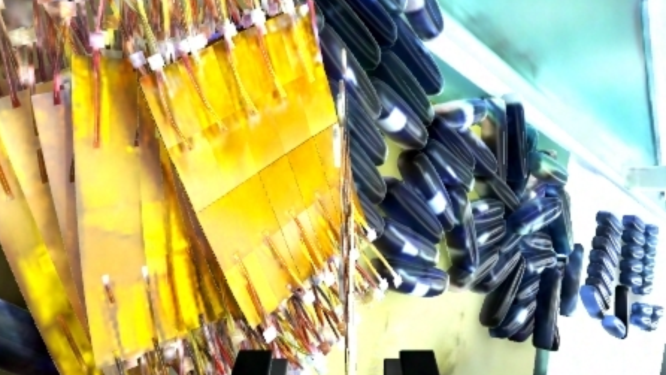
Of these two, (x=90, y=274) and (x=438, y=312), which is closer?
(x=90, y=274)

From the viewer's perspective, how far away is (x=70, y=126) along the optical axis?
31.7 centimetres

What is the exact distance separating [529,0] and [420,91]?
36.0 centimetres

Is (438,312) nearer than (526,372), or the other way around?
(438,312)

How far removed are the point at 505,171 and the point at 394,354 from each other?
0.856ft

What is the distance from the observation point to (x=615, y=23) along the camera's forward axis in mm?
1211

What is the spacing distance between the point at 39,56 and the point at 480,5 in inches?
22.02

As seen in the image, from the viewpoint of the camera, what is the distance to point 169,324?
13.87 inches

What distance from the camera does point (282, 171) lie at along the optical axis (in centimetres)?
39.0

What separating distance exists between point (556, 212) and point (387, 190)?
325 millimetres

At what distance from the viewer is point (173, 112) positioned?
13.23 inches

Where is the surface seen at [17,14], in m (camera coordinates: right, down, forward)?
(-0.150, -0.082, 0.332)

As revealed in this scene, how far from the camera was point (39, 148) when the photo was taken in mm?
315

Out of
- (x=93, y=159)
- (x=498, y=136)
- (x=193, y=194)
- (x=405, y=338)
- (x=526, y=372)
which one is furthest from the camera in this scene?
(x=526, y=372)

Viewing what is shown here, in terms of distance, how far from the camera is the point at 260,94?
0.375 meters

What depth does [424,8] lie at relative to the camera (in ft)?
2.006

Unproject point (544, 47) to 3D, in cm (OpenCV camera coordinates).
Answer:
(29.1, -19.2, 93.4)
